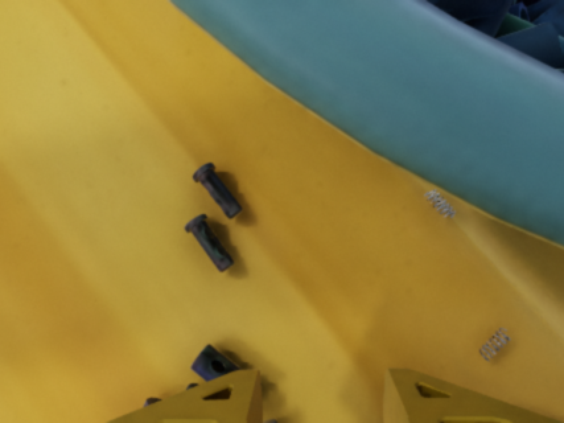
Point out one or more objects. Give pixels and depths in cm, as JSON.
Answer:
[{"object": "dark plug", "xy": [223, 201], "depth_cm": 12.6}]

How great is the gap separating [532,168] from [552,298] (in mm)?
103

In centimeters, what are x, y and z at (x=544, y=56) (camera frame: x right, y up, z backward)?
(4.2, 2.5, -7.0)

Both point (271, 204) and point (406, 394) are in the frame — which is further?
point (271, 204)

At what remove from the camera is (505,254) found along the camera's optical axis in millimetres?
128

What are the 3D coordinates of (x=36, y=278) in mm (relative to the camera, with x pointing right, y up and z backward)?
(-71, -19, -129)

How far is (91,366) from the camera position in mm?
125

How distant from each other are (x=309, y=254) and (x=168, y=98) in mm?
65

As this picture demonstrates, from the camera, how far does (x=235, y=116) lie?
5.39 inches

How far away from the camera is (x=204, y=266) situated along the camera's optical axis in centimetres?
12.9

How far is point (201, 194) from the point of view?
5.23 inches

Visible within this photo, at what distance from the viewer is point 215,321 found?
0.414ft

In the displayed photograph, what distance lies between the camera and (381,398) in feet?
0.400

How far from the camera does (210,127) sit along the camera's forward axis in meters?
0.136

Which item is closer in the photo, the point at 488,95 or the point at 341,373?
the point at 488,95

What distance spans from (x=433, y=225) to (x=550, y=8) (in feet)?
0.201

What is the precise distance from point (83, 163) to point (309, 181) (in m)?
0.068

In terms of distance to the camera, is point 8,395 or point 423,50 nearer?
point 423,50
